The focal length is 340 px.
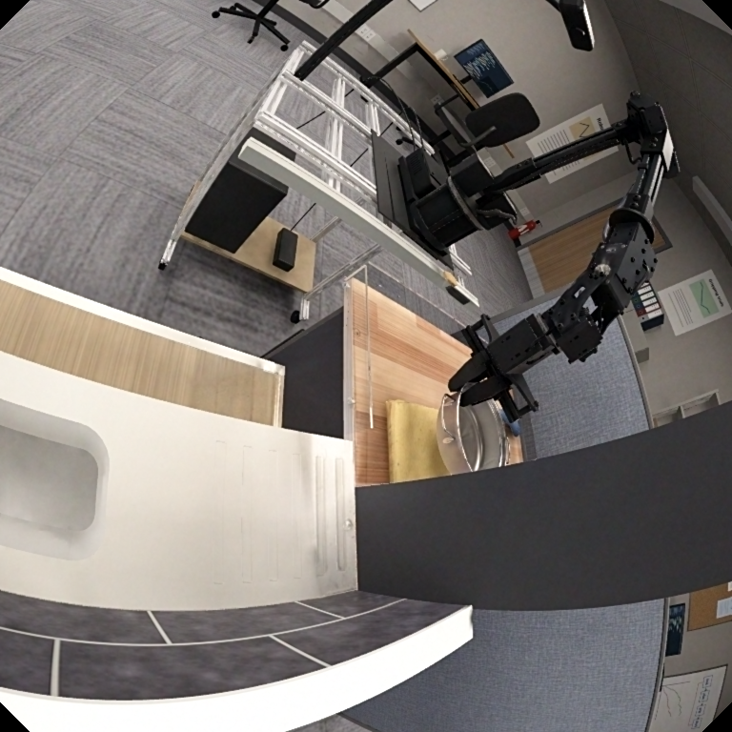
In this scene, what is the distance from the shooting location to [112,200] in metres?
0.692

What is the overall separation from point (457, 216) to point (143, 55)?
164.7 centimetres

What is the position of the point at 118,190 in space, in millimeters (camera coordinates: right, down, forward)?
(-708, -503, 709)

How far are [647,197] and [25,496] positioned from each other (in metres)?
0.564

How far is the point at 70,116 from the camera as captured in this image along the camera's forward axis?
1.919 feet

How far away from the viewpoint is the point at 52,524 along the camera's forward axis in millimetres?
155

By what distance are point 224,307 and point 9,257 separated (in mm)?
623

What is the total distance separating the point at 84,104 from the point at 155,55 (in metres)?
0.577

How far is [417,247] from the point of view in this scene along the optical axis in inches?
76.03

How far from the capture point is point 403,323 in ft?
1.244

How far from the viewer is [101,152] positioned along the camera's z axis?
0.673 metres

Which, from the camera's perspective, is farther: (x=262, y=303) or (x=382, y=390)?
(x=262, y=303)

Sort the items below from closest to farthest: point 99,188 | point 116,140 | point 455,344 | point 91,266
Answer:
point 455,344 < point 91,266 < point 99,188 < point 116,140

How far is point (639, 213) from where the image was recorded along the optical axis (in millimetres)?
205

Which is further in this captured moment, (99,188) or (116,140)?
(116,140)

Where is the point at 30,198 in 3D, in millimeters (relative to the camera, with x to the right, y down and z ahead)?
(-867, -432, 498)

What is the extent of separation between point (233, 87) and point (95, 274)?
49.71 inches

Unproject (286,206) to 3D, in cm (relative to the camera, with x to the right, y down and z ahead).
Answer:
(-30.9, -62.0, 120.7)

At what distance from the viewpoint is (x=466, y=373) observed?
30.1 cm

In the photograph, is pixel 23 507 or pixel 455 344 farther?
pixel 455 344

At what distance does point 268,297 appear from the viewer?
1017mm

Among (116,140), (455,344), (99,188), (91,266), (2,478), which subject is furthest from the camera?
(116,140)

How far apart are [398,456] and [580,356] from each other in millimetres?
173
